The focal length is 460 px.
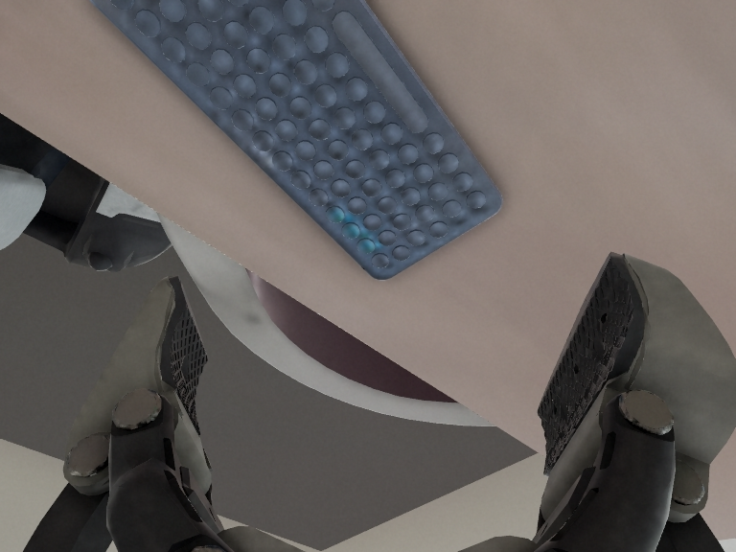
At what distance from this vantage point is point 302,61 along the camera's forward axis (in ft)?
0.875

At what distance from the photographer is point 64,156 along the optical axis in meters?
0.745

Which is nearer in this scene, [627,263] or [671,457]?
[671,457]

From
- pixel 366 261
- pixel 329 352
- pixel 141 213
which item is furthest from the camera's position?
pixel 141 213

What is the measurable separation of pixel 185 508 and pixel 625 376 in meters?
0.074

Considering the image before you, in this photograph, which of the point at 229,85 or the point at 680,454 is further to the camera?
the point at 229,85

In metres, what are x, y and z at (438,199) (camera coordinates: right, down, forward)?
(0.049, -0.053, 0.320)

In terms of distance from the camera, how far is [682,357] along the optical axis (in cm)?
7.6

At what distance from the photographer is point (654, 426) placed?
0.070 meters

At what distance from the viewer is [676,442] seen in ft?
0.268

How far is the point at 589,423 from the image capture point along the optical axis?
0.083m

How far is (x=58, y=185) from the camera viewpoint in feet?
3.077

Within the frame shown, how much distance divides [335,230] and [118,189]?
0.611 meters

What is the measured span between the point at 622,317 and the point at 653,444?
0.026 metres

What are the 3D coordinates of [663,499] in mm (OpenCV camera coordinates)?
(40, 31, 62)

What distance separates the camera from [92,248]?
0.861m

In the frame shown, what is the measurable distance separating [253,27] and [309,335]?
1.170ft
